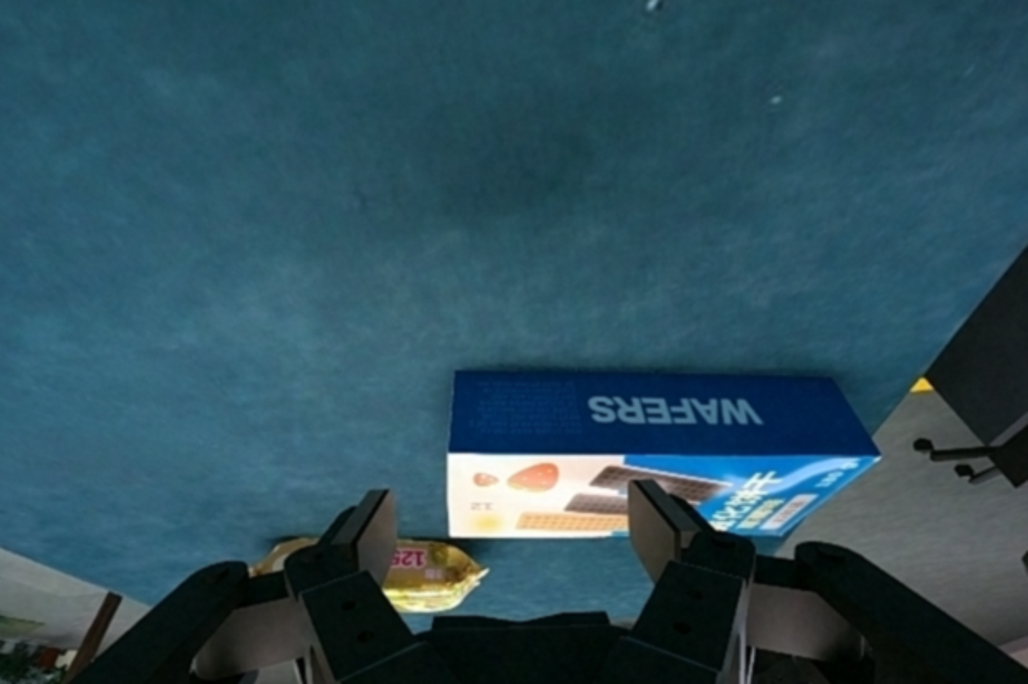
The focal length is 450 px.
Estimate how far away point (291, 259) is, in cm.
19.2
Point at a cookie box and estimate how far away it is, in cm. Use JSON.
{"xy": [743, 465], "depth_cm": 22.2}
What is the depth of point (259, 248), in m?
0.188
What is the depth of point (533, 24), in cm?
13.4
